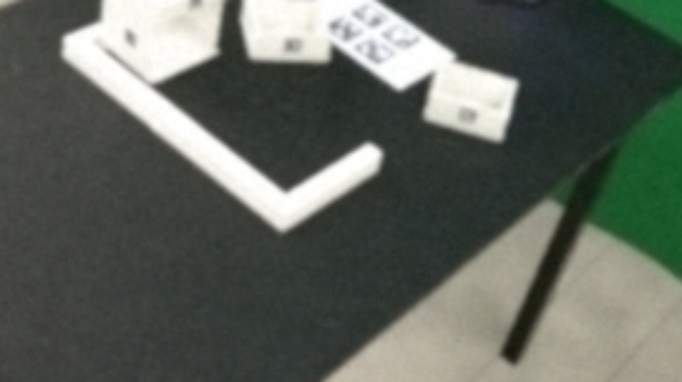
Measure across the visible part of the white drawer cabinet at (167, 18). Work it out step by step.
Real span ≈ 14.4 cm
Endpoints: (103, 13), (218, 23)
Apparent span = √((218 - 103)² + (23 - 13)²) = 115 px
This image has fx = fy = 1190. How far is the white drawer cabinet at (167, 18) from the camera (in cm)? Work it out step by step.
Distance = focal length · real span / apparent span = 1190 · 14.4 / 115 = 149.0 cm
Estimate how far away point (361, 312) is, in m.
1.30
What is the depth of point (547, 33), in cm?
180.3
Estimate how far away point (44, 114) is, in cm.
142.3
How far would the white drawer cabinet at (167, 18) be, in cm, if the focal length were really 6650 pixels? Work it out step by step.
Distance = focal length · real span / apparent span = 6650 · 14.4 / 115 = 832.7 cm
